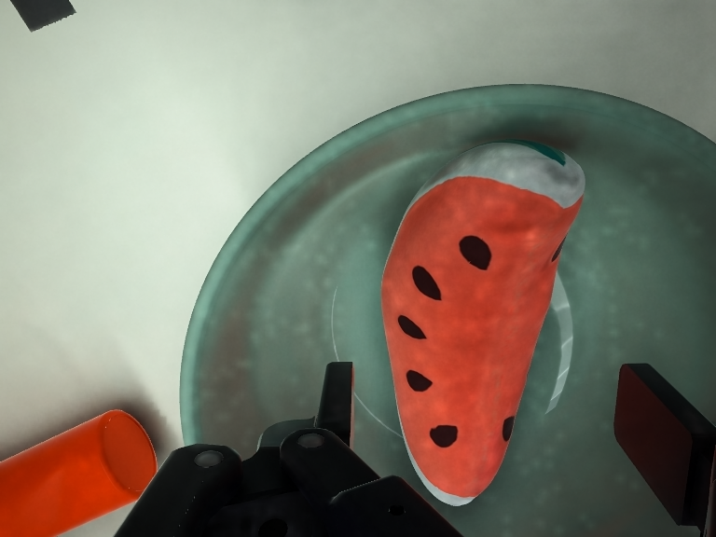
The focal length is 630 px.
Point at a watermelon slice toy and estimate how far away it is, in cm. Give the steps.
Pixel: (444, 362)
Edge pixels: (381, 289), (537, 336)
Span in the image = √((537 - 381)² + (336 - 289)²) = 163 px
True span ≈ 5.1 cm
Distance from the camera = focal length × true span / span in the image = 630 × 5.1 / 163 = 19.7 cm
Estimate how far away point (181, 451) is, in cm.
11.4
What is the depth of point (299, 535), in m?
0.114
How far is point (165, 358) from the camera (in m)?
0.255
